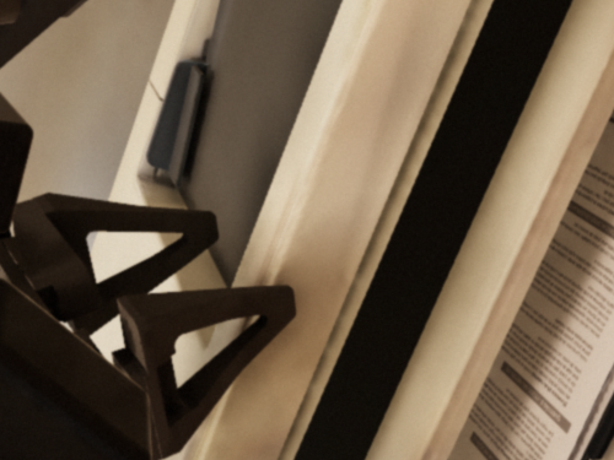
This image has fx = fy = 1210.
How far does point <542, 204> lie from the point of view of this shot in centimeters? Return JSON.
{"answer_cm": 53.1}

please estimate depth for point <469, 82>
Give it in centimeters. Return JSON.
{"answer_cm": 58.2}

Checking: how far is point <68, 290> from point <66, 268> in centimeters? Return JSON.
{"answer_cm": 0.9}

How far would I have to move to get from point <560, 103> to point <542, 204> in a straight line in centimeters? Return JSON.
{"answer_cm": 4.4}

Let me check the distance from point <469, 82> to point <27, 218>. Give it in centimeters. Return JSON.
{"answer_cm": 22.0}

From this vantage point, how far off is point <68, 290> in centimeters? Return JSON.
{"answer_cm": 46.0}

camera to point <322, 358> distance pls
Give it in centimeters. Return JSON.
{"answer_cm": 52.6}

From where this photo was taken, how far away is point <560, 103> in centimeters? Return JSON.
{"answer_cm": 53.0}

